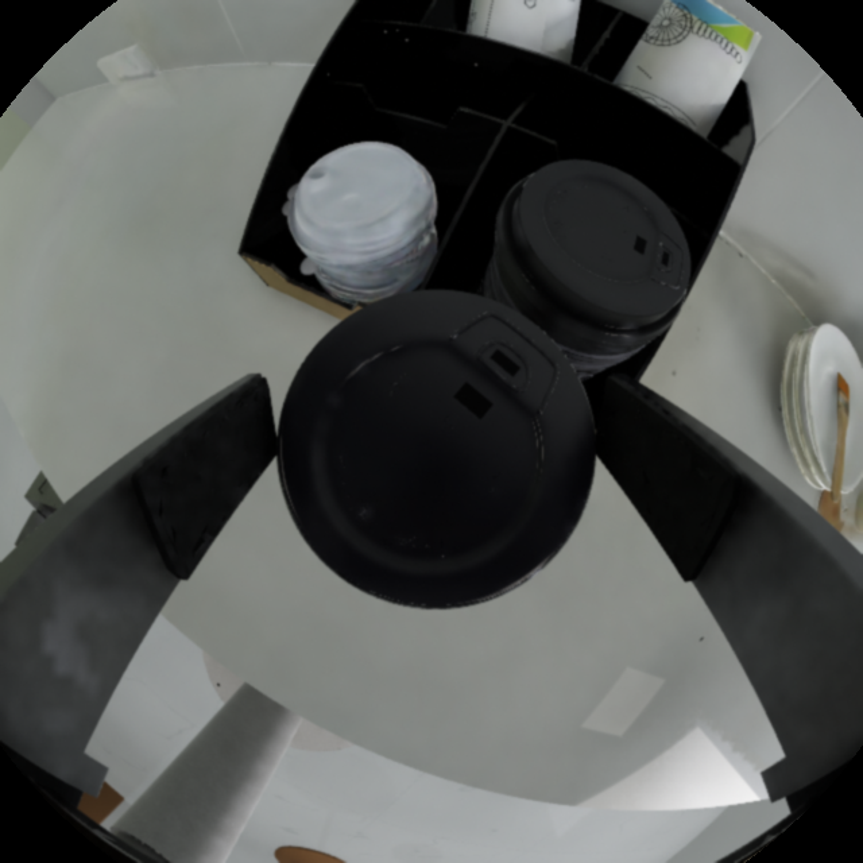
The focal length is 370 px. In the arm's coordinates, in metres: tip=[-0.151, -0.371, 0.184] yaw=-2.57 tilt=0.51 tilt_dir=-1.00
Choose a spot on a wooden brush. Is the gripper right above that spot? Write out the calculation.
Wooden brush: at (842, 389)
Spot straight below the gripper: (436, 442)
Gap right in the picture ≈ 0.398 m
Gap up in the picture ≈ 0.045 m
Picture right, in the arm's axes = (cos(yaw), sin(yaw)) = (cos(-2.57), sin(-2.57)) = (-0.841, -0.541)
Picture up, in the arm's axes = (-sin(yaw), cos(yaw)) = (0.541, -0.841)
Move = gap right × picture right + gap up × picture up = 0.398 × (-0.841, -0.541) + 0.045 × (0.541, -0.841) = (-0.310, -0.253) m
Target = tip + move = (-0.151, -0.371) + (-0.310, -0.253) = (-0.461, -0.624) m
Length of the move = √((-0.310)² + (-0.253)²) = 0.400 m
Lined up (within 0.02 m)? 0.400 ≥ 0.02, so no
